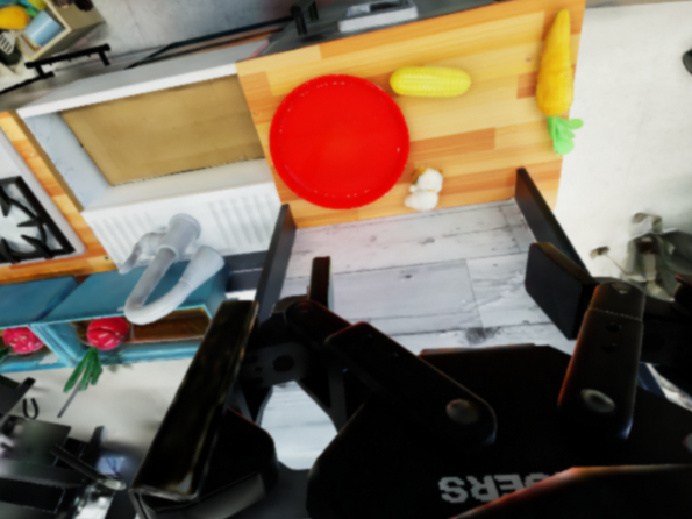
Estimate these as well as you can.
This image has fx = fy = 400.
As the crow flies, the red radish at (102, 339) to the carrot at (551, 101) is 65.8 cm.
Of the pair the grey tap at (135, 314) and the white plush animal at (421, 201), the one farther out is the white plush animal.
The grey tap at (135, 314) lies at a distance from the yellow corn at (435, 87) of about 42.9 cm.
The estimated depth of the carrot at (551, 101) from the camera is 45.7 cm.
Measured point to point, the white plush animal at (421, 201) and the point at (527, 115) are 16.6 cm apart.
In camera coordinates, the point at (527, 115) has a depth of 50.4 cm.
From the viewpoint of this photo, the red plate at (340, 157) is 54.3 cm away.
